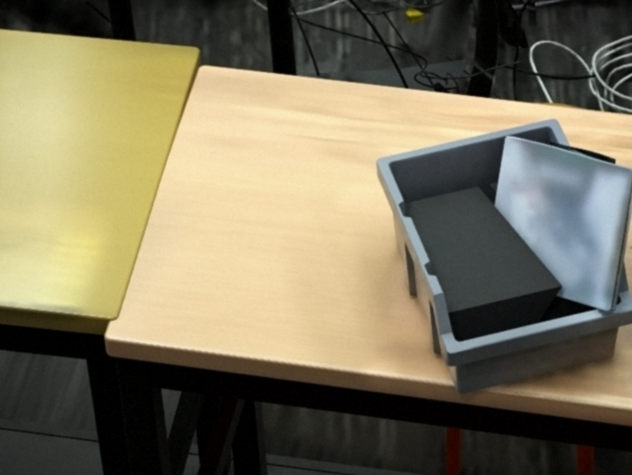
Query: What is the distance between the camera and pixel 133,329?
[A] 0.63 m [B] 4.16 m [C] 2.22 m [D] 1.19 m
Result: B
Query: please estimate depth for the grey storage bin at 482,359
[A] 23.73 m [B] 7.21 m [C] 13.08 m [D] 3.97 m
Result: D
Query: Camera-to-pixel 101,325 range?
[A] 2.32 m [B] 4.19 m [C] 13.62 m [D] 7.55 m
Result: B
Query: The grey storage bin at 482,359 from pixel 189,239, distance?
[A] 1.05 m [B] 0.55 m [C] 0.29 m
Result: B
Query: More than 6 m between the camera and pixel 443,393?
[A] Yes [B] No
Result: B
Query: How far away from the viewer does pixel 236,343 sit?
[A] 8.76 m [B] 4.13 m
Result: B
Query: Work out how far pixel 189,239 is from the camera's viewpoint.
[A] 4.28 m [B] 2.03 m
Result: A
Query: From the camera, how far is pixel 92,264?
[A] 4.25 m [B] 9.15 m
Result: A
